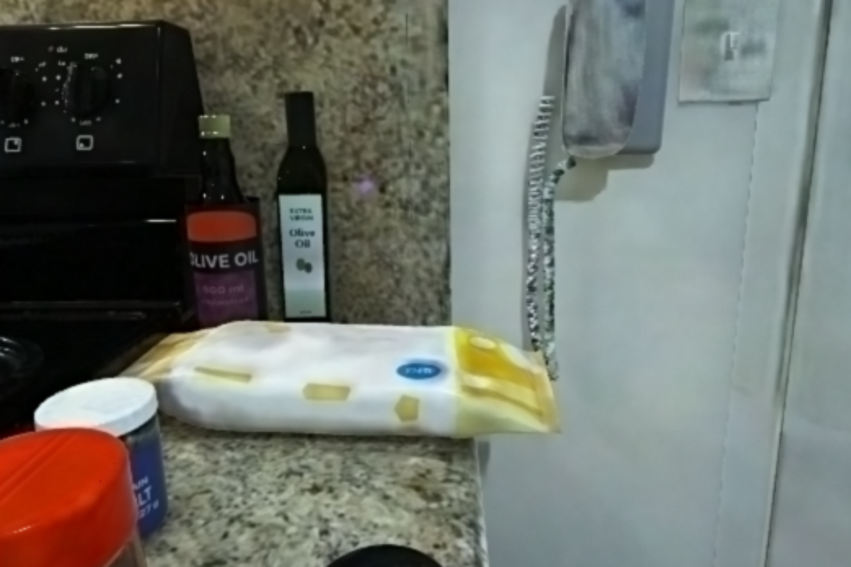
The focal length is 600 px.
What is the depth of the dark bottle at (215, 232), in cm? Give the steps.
Physical span: about 7.1 cm
Endpoints: (187, 236), (262, 228)
Span in pixels = sqrt((262 - 187)^2 + (236 - 228)^2) = 75 px
Depth = focal length * physical span / span in pixels = 600 * 7.1 / 75 = 56.8 cm
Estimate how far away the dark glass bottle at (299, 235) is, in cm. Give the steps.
Physical span: about 5.2 cm
Endpoints: (279, 236), (330, 234)
Span in pixels = sqrt((330 - 279)^2 + (236 - 234)^2) = 51 px
Depth = focal length * physical span / span in pixels = 600 * 5.2 / 51 = 61.2 cm
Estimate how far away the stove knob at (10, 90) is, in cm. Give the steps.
Physical span: about 4.9 cm
Endpoints: (5, 120), (15, 70)
Span in pixels = sqrt((15 - 5)^2 + (120 - 70)^2) = 51 px
Depth = focal length * physical span / span in pixels = 600 * 4.9 / 51 = 57.6 cm
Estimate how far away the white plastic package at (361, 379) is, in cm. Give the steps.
Physical span: about 35.6 cm
Endpoints: (120, 373), (550, 384)
Span in pixels = sqrt((550 - 120)^2 + (384 - 373)^2) = 430 px
Depth = focal length * physical span / span in pixels = 600 * 35.6 / 430 = 49.7 cm
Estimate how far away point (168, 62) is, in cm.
59.2
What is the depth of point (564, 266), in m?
0.698
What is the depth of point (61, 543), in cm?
15.8
